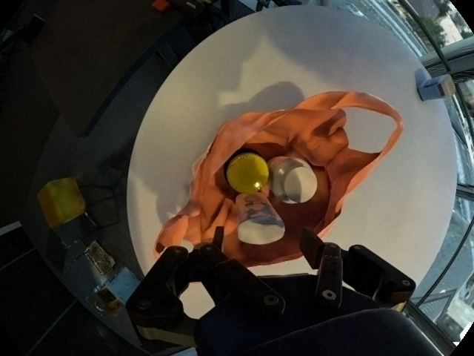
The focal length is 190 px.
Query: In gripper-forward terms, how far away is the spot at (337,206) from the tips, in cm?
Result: 1.7 centimetres.
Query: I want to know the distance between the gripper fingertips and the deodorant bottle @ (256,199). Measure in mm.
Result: 87 millimetres.
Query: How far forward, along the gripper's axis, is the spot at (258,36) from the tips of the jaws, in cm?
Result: 13.3 centimetres.
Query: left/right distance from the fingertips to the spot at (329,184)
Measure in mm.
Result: Right: 135 millimetres.
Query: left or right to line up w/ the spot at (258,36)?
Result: Right.
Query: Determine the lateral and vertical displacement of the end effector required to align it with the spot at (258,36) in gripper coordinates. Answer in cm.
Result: Right: 1.8 centimetres; up: 27.0 centimetres.
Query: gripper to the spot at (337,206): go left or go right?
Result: Right.
